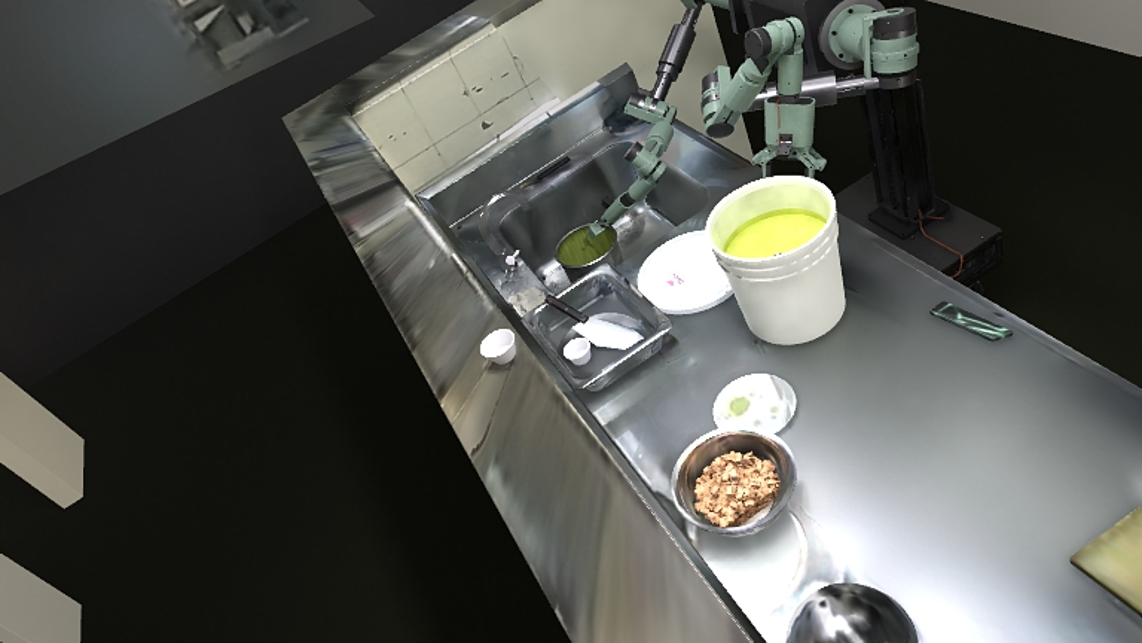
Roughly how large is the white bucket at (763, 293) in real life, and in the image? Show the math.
True size: about 35.2 cm
Opposite edges: (765, 178), (788, 344)
Apparent size = sqrt((788 - 765)^2 + (344 - 178)^2) = 168 px
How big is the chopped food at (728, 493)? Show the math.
True size: about 15.3 cm
Opposite edges: (704, 514), (768, 460)
Apparent size = sqrt((768 - 704)^2 + (514 - 460)^2) = 84 px
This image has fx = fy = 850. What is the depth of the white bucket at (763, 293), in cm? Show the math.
Depth = focal length * true size / apparent size = 850 * 35.2 / 168 = 178.1 cm
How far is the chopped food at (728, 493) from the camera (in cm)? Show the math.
Depth = focal length * true size / apparent size = 850 * 15.3 / 84 = 154.8 cm
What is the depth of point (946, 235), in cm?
259.3
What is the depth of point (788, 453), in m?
1.524
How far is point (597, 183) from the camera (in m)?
2.667
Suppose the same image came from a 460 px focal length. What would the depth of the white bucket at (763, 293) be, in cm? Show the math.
Depth = focal length * true size / apparent size = 460 * 35.2 / 168 = 96.4 cm
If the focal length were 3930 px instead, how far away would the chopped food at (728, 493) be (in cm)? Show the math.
Depth = focal length * true size / apparent size = 3930 * 15.3 / 84 = 715.8 cm
